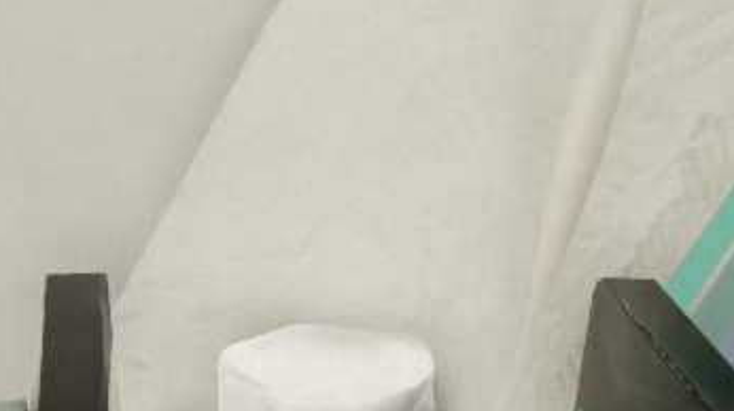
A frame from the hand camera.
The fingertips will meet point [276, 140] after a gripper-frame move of one centimetre left, two centimetres up and two centimetres forward.
